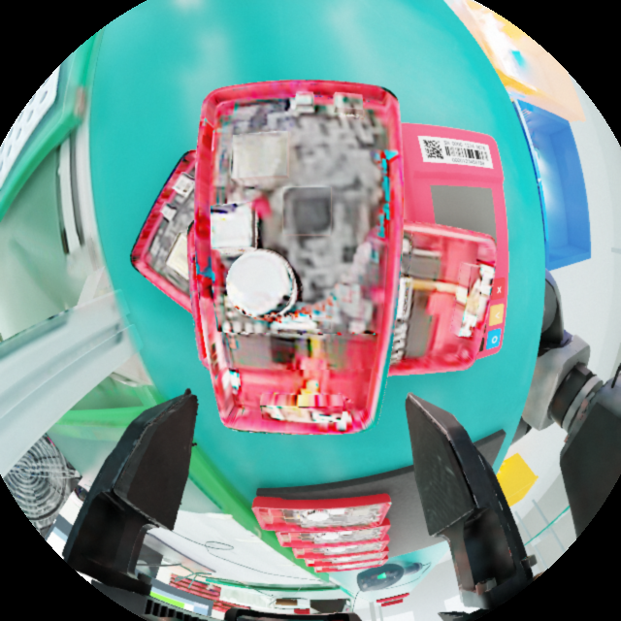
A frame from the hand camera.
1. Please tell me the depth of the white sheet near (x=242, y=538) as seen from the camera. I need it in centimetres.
18.1cm
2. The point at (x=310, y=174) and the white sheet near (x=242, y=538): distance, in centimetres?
33.1cm
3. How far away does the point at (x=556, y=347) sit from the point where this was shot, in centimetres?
20.2cm
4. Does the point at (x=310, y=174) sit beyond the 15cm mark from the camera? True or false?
false
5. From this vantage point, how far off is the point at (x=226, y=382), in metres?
0.089m
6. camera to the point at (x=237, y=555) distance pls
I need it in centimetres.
21.0cm
